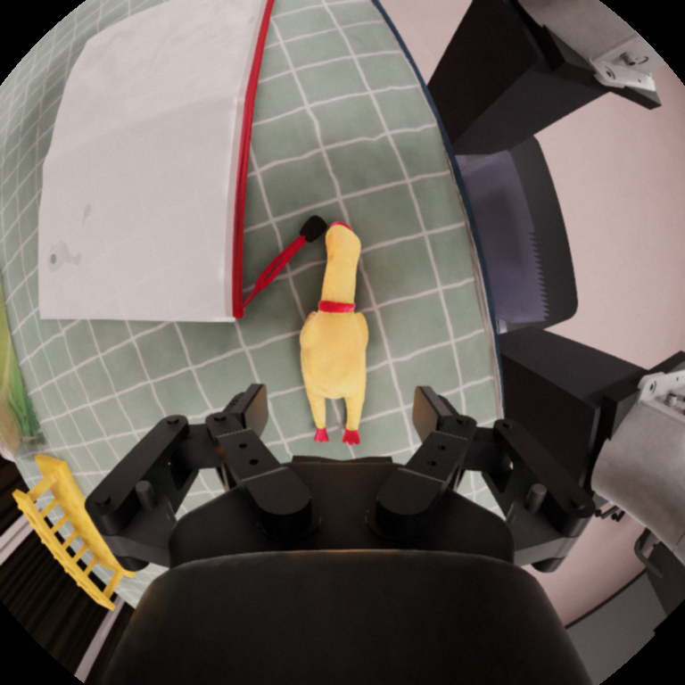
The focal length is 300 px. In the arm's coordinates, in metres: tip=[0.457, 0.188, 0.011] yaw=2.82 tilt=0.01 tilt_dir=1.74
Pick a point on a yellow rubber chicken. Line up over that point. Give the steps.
Yellow rubber chicken: at (340, 366)
Spot straight below the gripper: (340, 382)
Gap right in the picture ~ 0.000 m
Gap up in the picture ~ 0.010 m
Picture right, in the arm's axes = (cos(yaw), sin(yaw)) = (cos(2.82), sin(2.82)) = (-0.949, 0.316)
Picture up, in the arm's axes = (-sin(yaw), cos(yaw)) = (-0.316, -0.949)
Move = gap right * picture right + gap up * picture up = 0.000 * (-0.949, 0.316) + 0.010 * (-0.316, -0.949) = (-0.003, -0.009) m
Goal = tip + move = (0.457, 0.188) + (-0.003, -0.009) = (0.454, 0.179) m
Length of the move = sqrt((-0.003)**2 + (-0.009)**2) = 0.009 m
Lined up already (within 0.02 m)? 0.009 < 0.02, so yes
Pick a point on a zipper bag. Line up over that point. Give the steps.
Zipper bag: at (160, 93)
Spot straight below the gripper: (340, 382)
Gap right in the picture ~ -0.149 m
Gap up in the picture ~ 0.226 m
Picture right, in the arm's axes = (cos(yaw), sin(yaw)) = (cos(2.82), sin(2.82)) = (-0.949, 0.316)
Picture up, in the arm's axes = (-sin(yaw), cos(yaw)) = (-0.316, -0.949)
Move = gap right * picture right + gap up * picture up = -0.149 * (-0.949, 0.316) + 0.226 * (-0.316, -0.949) = (0.070, -0.262) m
Goal = tip + move = (0.457, 0.188) + (0.070, -0.262) = (0.527, -0.074) m
Length of the move = sqrt(0.070**2 + (-0.262)**2) = 0.271 m
Lined up already (within 0.02 m)? 0.271 >= 0.02, so no
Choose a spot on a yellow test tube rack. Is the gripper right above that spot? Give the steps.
Yellow test tube rack: at (57, 485)
Spot straight below the gripper: (340, 382)
Gap right in the picture ~ -0.379 m
Gap up in the picture ~ -0.181 m
Picture right, in the arm's axes = (cos(yaw), sin(yaw)) = (cos(2.82), sin(2.82)) = (-0.949, 0.316)
Picture up, in the arm's axes = (-sin(yaw), cos(yaw)) = (-0.316, -0.949)
Move = gap right * picture right + gap up * picture up = -0.379 * (-0.949, 0.316) + (-0.181) * (-0.316, -0.949) = (0.417, 0.052) m
Goal = tip + move = (0.457, 0.188) + (0.417, 0.052) = (0.874, 0.240) m
Length of the move = sqrt(0.417**2 + 0.052**2) = 0.420 m
Lined up (within 0.02 m)? 0.420 >= 0.02, so no
